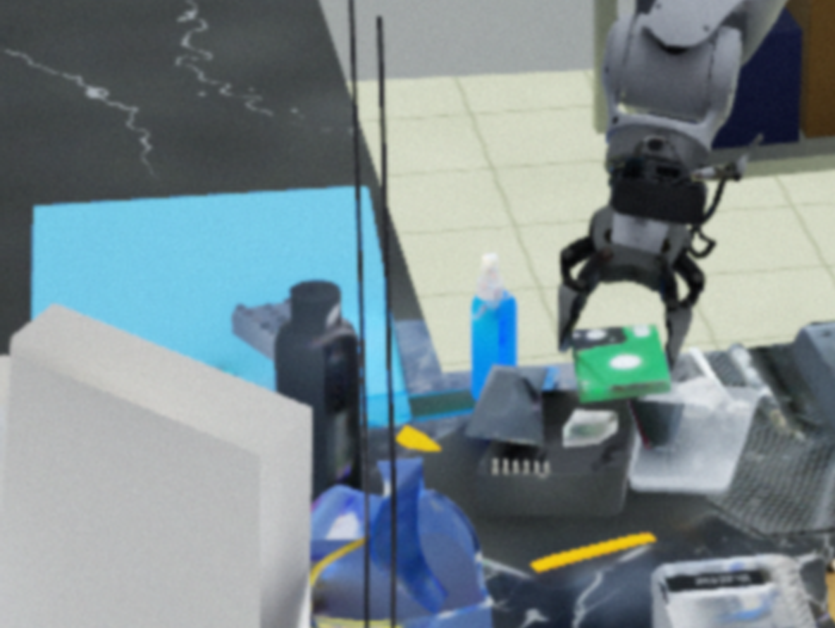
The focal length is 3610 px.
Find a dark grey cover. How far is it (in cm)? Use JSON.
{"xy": [506, 404], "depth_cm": 279.7}
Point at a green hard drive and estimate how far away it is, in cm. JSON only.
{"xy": [597, 354], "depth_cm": 276.1}
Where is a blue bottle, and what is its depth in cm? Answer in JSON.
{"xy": [499, 342], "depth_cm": 287.3}
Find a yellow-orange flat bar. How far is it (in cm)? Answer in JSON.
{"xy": [549, 559], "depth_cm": 267.2}
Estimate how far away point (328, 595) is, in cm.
245.3
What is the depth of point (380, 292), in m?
3.075
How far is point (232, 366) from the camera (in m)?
2.948
